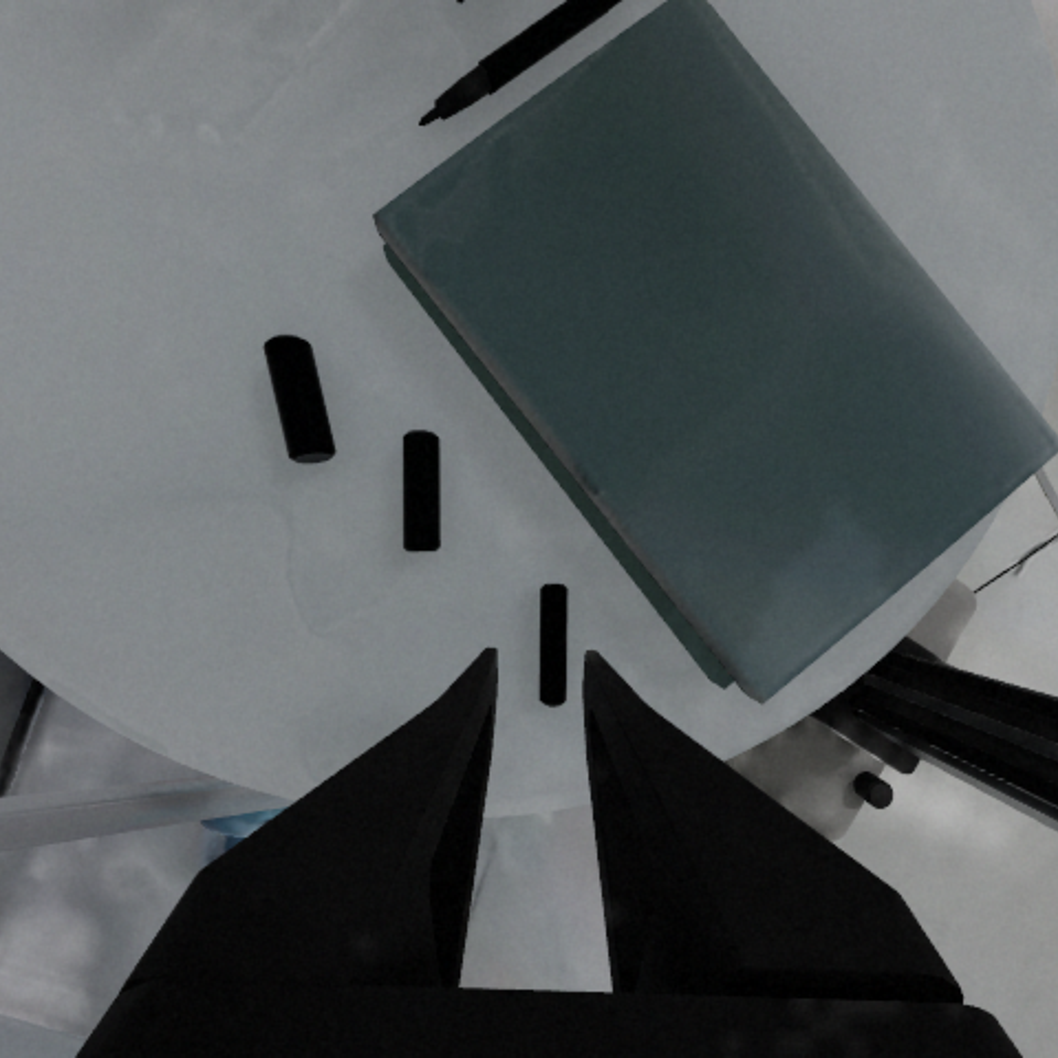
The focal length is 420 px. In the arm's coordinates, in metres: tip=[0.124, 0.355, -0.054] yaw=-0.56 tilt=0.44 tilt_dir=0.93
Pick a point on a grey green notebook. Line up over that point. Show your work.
Grey green notebook: pixel (693, 234)
Going straight down, the gripper lands at: (535, 633)
Offset right in the image ≈ 0.050 m
Offset up in the image ≈ 0.144 m
Image right, in the arm's axes = (cos(yaw), sin(yaw)) = (cos(-0.56), sin(-0.56)) = (0.847, -0.531)
Image up, in the arm's axes = (-sin(yaw), cos(yaw)) = (0.531, 0.847)
Move = offset right × image right + offset up × image up = 0.050 × (0.847, -0.531) + 0.144 × (0.531, 0.847) = (0.119, 0.095) m
Target = tip + move = (0.124, 0.355) + (0.119, 0.095) = (0.243, 0.450) m
Distance to move = √(0.119² + 0.095²) = 0.152 m
Already lined up (within 0.02 m)? 0.152 ≥ 0.02, so no
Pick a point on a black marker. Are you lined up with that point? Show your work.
Black marker: pixel (521, 49)
Going straight down, the gripper lands at: (535, 633)
Offset right in the image ≈ -0.012 m
Offset up in the image ≈ 0.220 m
Image right, in the arm's axes = (cos(yaw), sin(yaw)) = (cos(-0.56), sin(-0.56)) = (0.847, -0.531)
Image up, in the arm's axes = (-sin(yaw), cos(yaw)) = (0.531, 0.847)
Move = offset right × image right + offset up × image up = -0.012 × (0.847, -0.531) + 0.220 × (0.531, 0.847) = (0.107, 0.193) m
Target = tip + move = (0.124, 0.355) + (0.107, 0.193) = (0.231, 0.548) m
Distance to move = √(0.107² + 0.193²) = 0.221 m
Lined up (within 0.02 m)? 0.221 ≥ 0.02, so no
